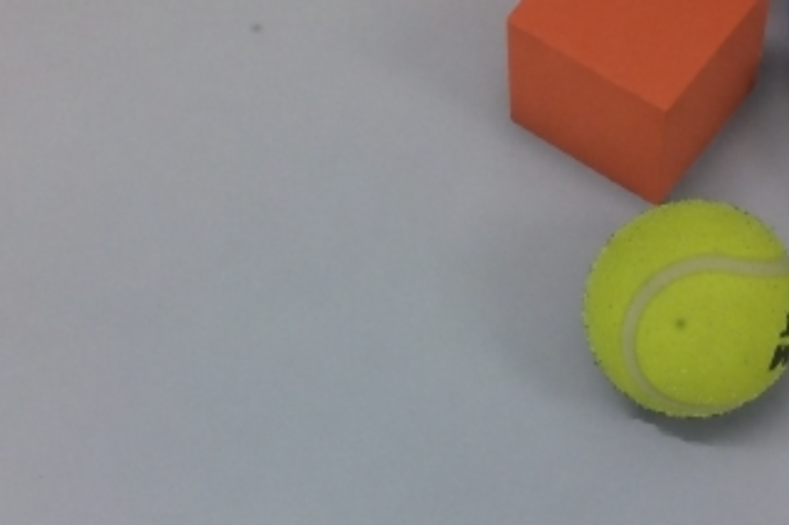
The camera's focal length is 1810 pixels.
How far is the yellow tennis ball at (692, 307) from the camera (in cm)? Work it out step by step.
Actual size ≈ 6.6 cm
Endpoints: (648, 209), (738, 406)
Size in the image = √((738 - 648)² + (406 - 209)²) = 217 px
Depth = focal length · actual size / size in the image = 1810 · 6.6 / 217 = 55.1 cm
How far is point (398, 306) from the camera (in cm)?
61.0
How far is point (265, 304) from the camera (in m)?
0.616
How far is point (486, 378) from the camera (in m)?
0.596
